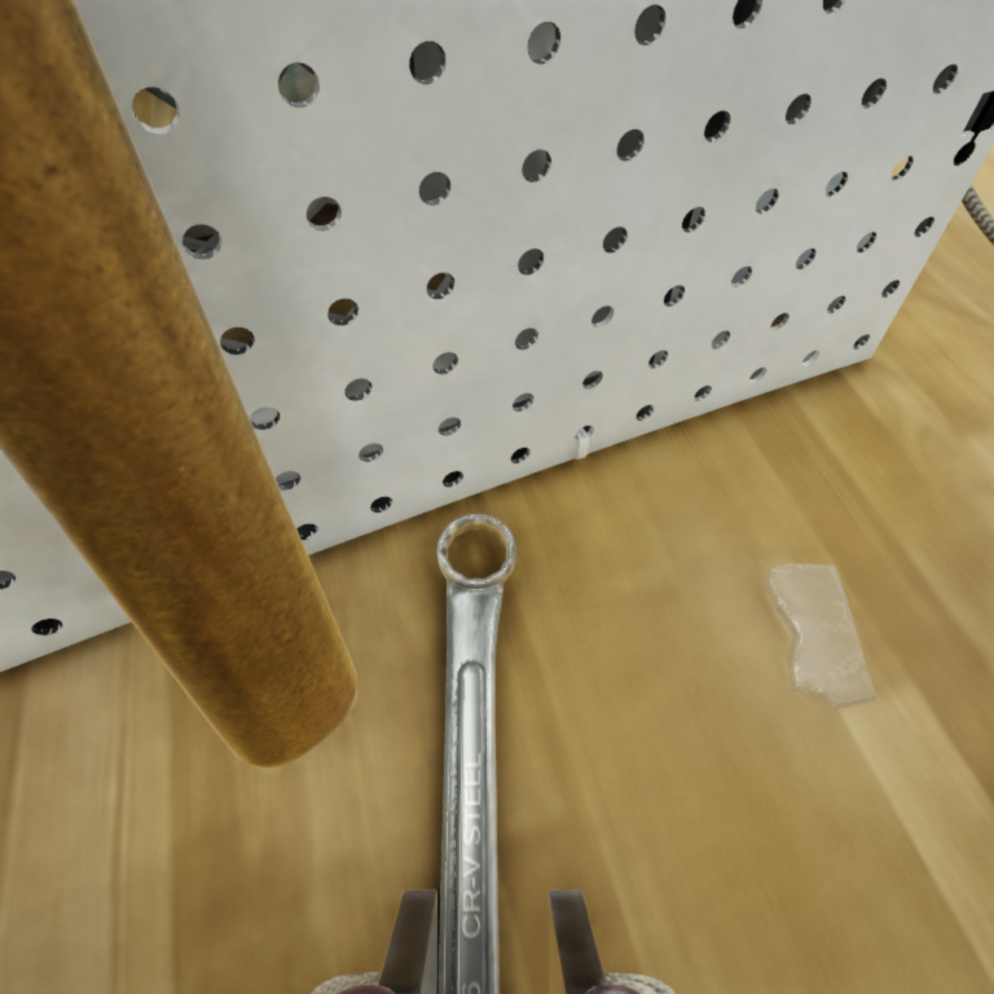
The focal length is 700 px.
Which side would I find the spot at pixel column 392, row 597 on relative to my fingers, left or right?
Left
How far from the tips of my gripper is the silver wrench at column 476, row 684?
Approximately 2.6 inches
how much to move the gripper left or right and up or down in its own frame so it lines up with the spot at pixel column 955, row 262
8.8 inches to the right and 8.7 inches up
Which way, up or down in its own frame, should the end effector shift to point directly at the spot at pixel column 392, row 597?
Up
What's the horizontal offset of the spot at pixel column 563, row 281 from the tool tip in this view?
0.8 inches to the right
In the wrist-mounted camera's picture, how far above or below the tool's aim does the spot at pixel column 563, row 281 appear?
6.1 inches up
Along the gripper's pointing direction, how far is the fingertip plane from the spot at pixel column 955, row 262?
Approximately 7.0 inches
